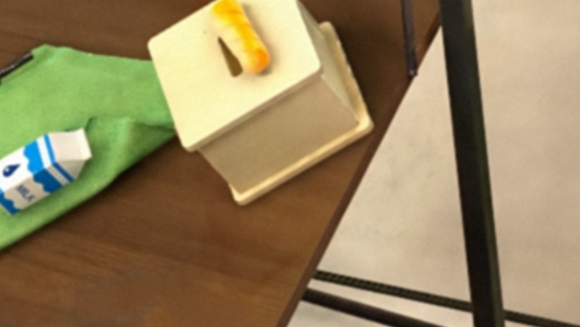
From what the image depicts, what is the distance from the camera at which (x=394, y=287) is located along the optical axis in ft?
12.683

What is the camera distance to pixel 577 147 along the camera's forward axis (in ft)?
12.832

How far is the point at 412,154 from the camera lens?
13.215 feet

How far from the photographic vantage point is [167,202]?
3191mm

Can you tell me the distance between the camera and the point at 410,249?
3.953 meters

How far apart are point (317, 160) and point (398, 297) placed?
0.764 metres

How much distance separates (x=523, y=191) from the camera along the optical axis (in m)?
3.917

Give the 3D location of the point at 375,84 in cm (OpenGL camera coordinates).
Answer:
(8.1, 7.5, -314.7)

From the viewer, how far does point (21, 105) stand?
132.02 inches

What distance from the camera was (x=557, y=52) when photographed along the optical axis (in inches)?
157.53

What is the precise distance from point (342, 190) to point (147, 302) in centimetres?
21.6

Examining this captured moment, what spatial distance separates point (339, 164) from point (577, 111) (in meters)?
0.878

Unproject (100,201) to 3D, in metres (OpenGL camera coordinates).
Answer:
(-0.185, -0.037, -3.234)

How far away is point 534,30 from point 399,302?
0.386 m
